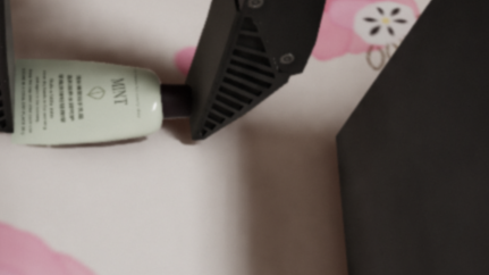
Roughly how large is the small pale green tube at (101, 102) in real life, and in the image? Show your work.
Actual size ≈ 5.0 cm
Opposite edges: (14, 102), (161, 102)
Apparent size = 161 - 14 = 147 px
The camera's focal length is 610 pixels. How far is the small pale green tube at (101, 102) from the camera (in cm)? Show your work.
Distance from the camera = focal length · actual size / apparent size = 610 · 5.0 / 147 = 20.7 cm
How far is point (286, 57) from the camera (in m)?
0.197
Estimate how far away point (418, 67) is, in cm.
18.7
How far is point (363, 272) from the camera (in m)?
0.215
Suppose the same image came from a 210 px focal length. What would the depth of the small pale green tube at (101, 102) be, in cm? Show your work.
Distance from the camera = focal length · actual size / apparent size = 210 · 5.0 / 147 = 7.1 cm
